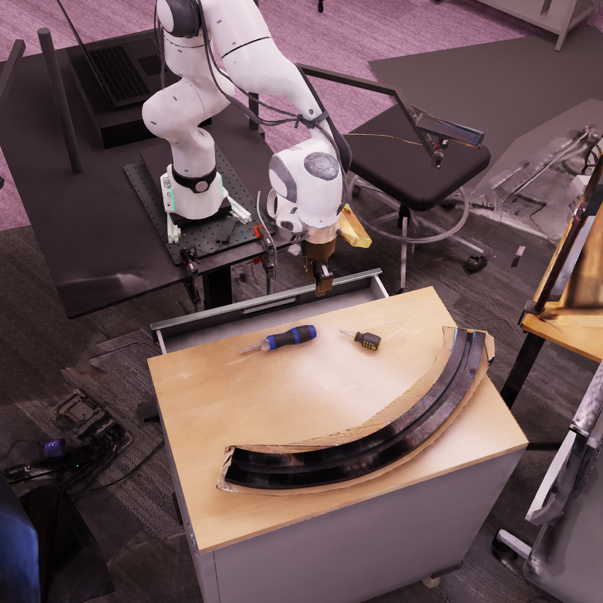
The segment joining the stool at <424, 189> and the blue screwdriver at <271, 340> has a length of 3.8 feet.
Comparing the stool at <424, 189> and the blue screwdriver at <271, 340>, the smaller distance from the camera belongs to the blue screwdriver.
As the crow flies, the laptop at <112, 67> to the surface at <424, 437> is 5.4 feet.
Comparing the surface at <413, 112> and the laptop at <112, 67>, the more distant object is the laptop at <112, 67>.
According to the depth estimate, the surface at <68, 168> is 7.2 feet from the camera.
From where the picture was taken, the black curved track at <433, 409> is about 4.8 feet away.
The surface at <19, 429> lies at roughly 8.1 feet from the camera.
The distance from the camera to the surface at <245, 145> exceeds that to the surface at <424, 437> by 2.9 feet.
